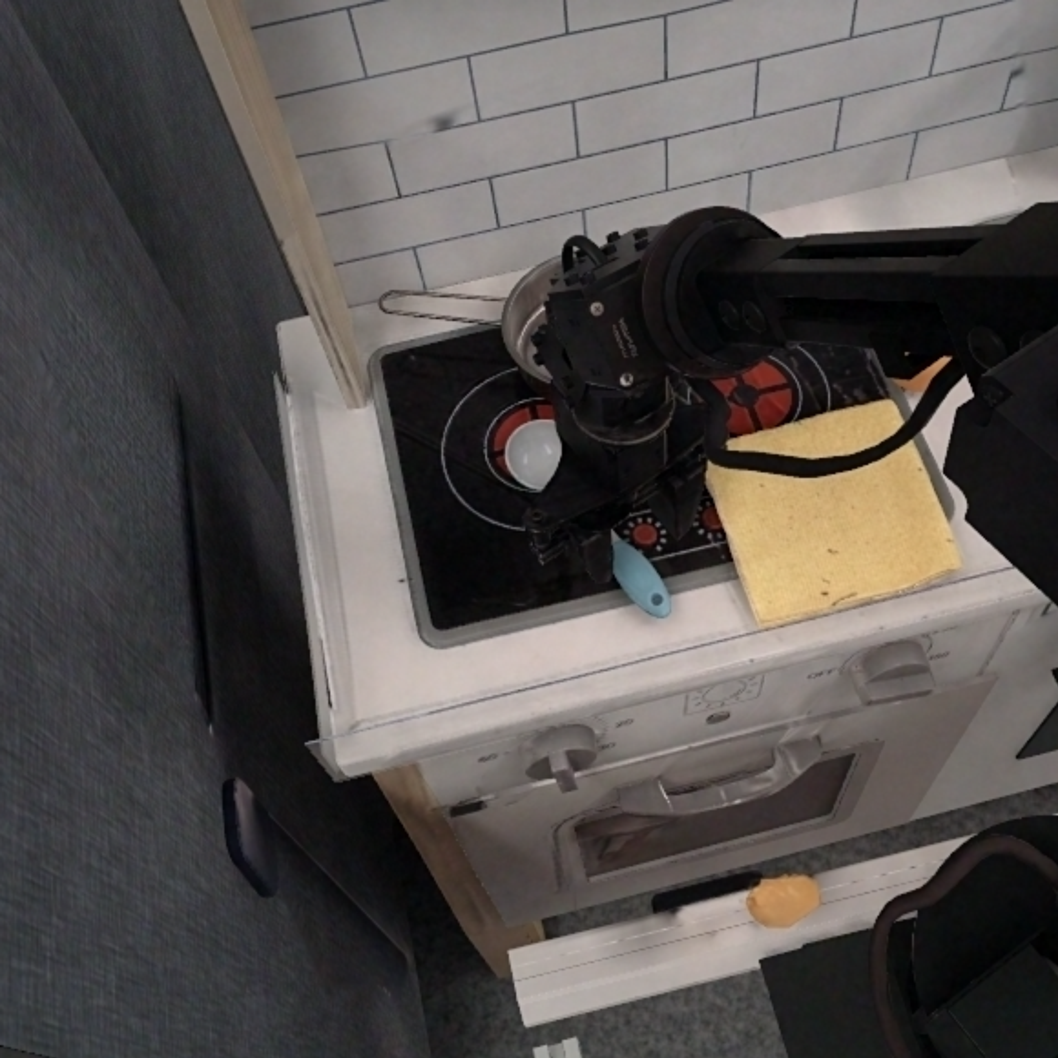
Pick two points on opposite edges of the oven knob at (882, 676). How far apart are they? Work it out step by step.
Physical size ≈ 4.0 cm
Edge pixels: (854, 685), (928, 663)
Apparent size = √((928 − 854)² + (685 − 663)²) = 77 px
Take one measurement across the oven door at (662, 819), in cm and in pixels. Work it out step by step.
Physical size ≈ 33.4 cm
Edge pixels: (472, 867), (955, 746)
Apparent size = √((955 − 472)² + (867 − 746)²) = 498 px
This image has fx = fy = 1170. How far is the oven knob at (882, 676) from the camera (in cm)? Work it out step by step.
Depth = focal length × physical size ÷ apparent size = 1170 × 4.0 ÷ 77 = 60.8 cm
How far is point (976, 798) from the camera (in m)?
0.953
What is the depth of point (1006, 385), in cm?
15.9
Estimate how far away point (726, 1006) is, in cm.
109.7
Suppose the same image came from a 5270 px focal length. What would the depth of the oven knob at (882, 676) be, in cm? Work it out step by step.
Depth = focal length × physical size ÷ apparent size = 5270 × 4.0 ÷ 77 = 273.8 cm
